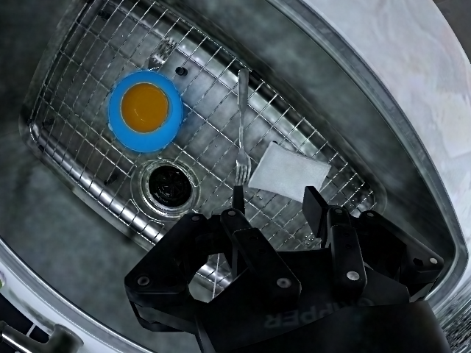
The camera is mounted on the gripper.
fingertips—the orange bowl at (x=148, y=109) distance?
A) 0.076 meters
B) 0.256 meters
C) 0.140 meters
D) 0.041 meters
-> B) 0.256 meters
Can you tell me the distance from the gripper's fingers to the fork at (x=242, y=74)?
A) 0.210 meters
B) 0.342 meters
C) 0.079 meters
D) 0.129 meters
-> A) 0.210 meters
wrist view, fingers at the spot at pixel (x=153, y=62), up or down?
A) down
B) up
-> B) up
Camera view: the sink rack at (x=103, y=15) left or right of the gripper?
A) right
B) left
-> B) left
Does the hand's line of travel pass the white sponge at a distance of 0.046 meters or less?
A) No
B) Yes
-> A) No
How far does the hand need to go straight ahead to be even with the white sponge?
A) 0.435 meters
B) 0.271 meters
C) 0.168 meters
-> C) 0.168 meters
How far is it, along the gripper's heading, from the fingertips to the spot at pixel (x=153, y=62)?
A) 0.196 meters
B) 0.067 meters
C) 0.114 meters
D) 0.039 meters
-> A) 0.196 meters
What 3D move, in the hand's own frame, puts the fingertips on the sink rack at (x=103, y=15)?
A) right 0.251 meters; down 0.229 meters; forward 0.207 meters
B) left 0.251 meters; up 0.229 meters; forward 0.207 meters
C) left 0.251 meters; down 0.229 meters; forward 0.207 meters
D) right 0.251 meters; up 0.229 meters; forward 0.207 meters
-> B) left 0.251 meters; up 0.229 meters; forward 0.207 meters
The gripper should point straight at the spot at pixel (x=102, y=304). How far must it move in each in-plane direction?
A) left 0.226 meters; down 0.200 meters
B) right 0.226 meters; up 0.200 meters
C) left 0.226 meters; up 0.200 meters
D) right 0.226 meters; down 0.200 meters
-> A) left 0.226 meters; down 0.200 meters
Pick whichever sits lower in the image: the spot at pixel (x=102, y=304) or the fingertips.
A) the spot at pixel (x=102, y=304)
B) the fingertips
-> A) the spot at pixel (x=102, y=304)
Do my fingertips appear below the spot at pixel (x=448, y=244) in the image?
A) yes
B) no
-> B) no
